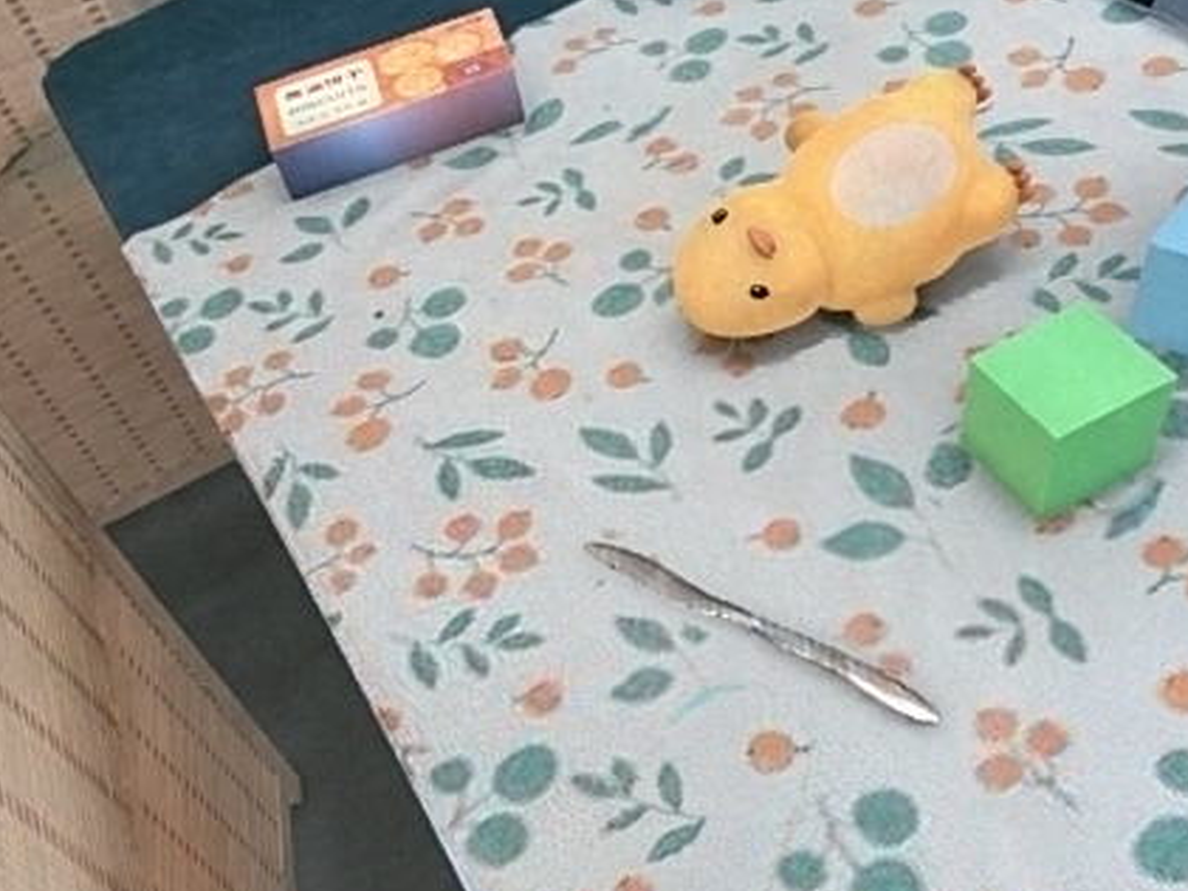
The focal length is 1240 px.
Which is more close to camera, the green cube seen at [1068, 398] or the yellow plush toy? Answer in a sentence.
Between the green cube seen at [1068, 398] and the yellow plush toy, the one closer to the camera is the green cube.
How far away from the viewer does the cookie box sit? Report lengths in cm. Tell me briefly.
The depth of the cookie box is 95.8 centimeters.
how big is the cookie box lengthwise
Report lengths in cm. Answer in a sentence.
The estimate for the length of the cookie box is 19.9 centimeters.
